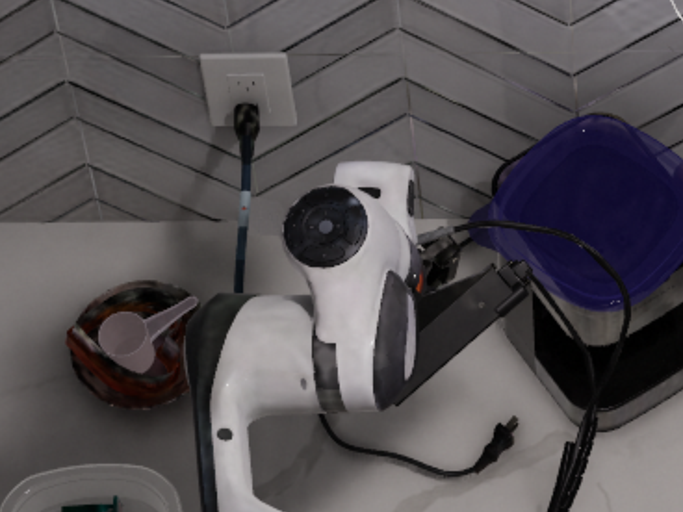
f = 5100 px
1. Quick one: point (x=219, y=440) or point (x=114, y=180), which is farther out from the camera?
point (x=114, y=180)
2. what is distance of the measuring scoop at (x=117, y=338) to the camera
4.68 m
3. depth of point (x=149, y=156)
4.64 m
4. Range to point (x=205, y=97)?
4.55 m
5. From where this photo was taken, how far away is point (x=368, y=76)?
4.51 m
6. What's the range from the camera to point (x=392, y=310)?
4.04 m
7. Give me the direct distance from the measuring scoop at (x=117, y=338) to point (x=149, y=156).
0.17 m
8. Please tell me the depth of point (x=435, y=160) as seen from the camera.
4.63 m
